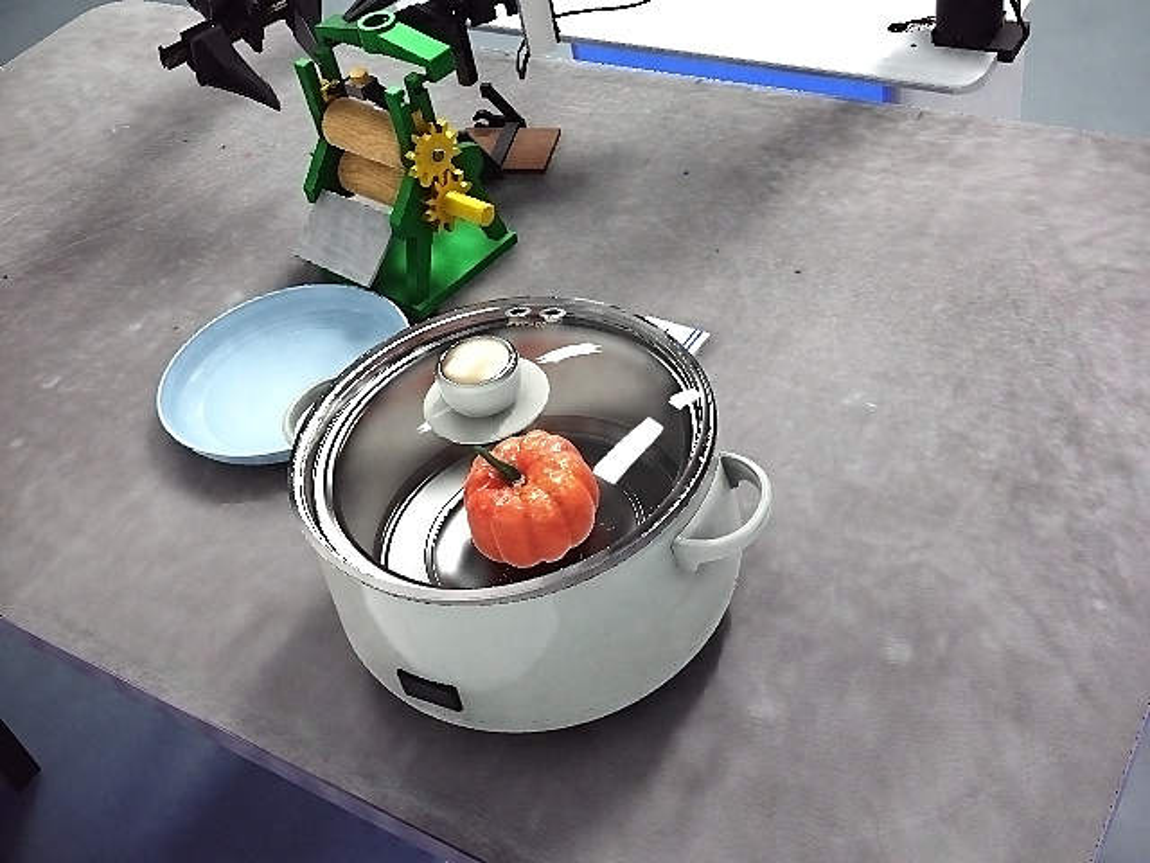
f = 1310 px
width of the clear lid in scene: 23cm
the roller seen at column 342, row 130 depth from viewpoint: 102cm
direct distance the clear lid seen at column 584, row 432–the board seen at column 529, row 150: 57cm
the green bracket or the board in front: the green bracket
